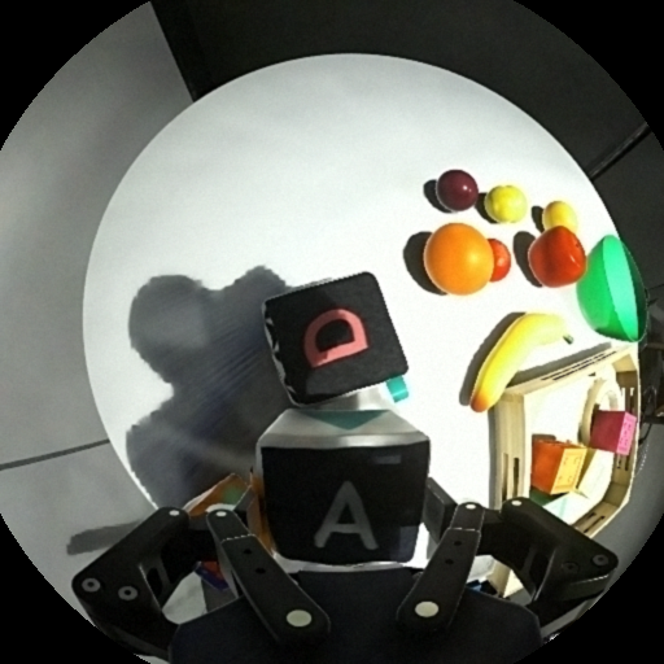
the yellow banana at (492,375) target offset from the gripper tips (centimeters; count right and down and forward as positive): (+14.3, -5.7, +7.7)
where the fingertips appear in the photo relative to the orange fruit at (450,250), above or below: below
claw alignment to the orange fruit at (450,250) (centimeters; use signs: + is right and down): (+9.3, -16.2)
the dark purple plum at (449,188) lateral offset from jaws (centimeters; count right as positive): +12.0
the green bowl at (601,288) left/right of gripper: right
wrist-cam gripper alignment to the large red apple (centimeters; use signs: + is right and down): (+23.7, -18.1)
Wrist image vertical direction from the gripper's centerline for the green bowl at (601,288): up
